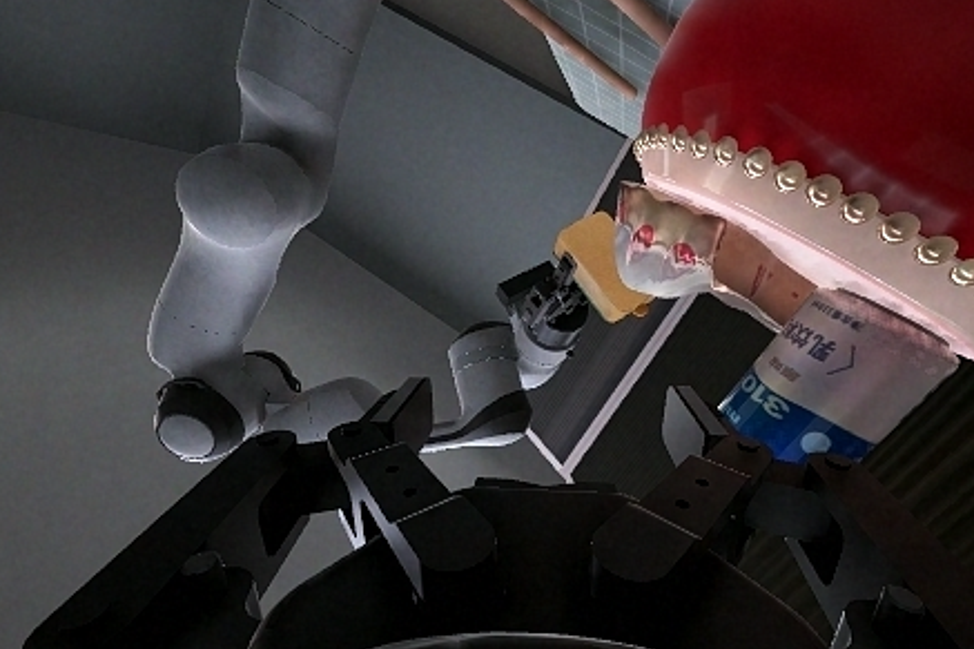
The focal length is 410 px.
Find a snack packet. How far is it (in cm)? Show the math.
Location: (734, 266)
Edges: (694, 294), (725, 218)
Size in pixels = √((725 - 694)² + (294 - 218)²) = 82 px
Physical size ≈ 4.4 cm
Depth = focal length · physical size / size in pixels = 410 · 4.4 / 82 = 22.0 cm
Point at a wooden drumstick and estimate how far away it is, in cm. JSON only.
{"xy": [627, 1], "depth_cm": 33.2}
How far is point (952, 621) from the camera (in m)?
0.059
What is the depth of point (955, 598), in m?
0.063
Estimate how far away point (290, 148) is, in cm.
52.1
